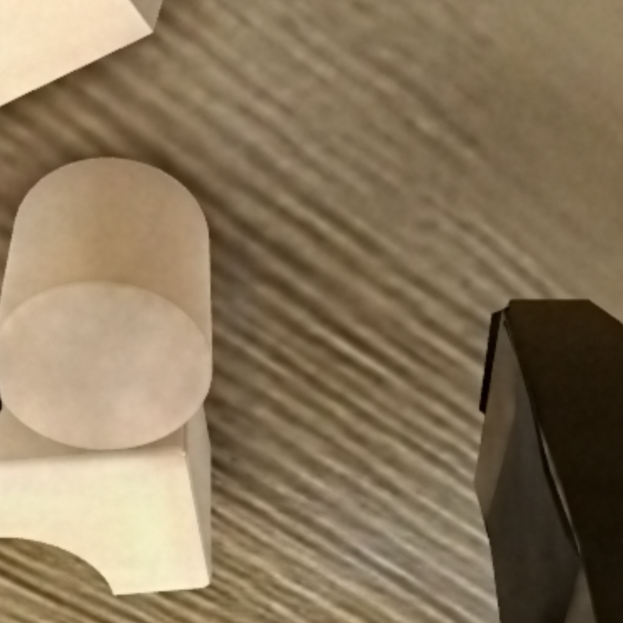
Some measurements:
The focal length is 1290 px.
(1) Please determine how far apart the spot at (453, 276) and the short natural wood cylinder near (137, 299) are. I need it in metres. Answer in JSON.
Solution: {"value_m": 0.058}
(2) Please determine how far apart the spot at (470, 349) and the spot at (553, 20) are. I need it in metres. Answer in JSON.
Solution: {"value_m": 0.058}
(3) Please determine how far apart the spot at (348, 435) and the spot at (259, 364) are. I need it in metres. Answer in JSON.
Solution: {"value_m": 0.022}
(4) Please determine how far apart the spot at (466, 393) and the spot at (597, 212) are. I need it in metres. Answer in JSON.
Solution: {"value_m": 0.039}
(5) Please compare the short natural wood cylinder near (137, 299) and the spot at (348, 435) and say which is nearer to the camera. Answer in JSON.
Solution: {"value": "short natural wood cylinder near (137, 299)"}
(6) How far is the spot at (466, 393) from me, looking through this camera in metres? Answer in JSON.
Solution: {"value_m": 0.214}
